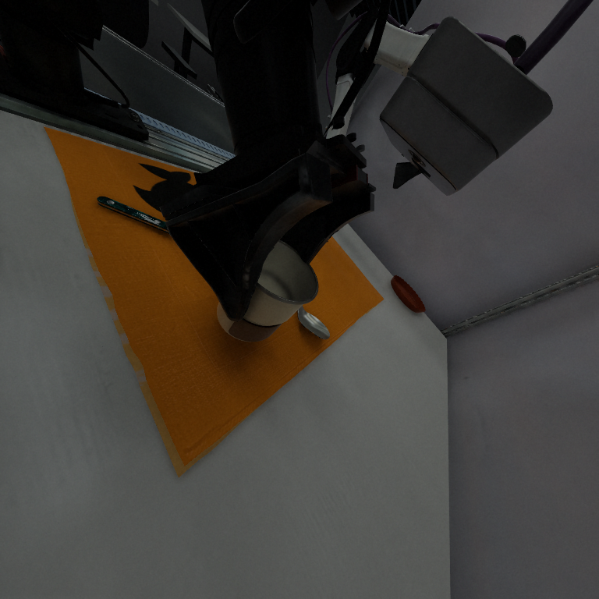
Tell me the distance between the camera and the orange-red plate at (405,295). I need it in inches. 28.6
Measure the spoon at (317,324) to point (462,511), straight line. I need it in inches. 12.9
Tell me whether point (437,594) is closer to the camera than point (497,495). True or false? true
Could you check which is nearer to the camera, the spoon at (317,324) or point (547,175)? spoon at (317,324)
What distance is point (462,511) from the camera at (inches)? 9.9
